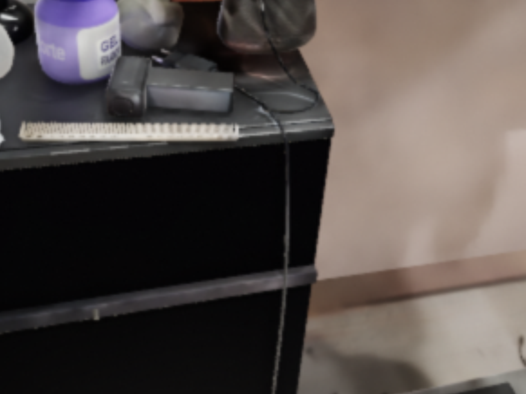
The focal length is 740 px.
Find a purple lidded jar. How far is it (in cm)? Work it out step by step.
Pixel: (62, 37)
Edge pixels: (36, 37), (121, 37)
Span in the image = 121 − 36 = 85 px
Physical span ≈ 8.7 cm
Depth = focal length × physical span / span in the image = 740 × 8.7 / 85 = 75.7 cm
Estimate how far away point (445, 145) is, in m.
1.525
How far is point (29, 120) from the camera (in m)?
0.750
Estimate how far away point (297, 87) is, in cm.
85.3
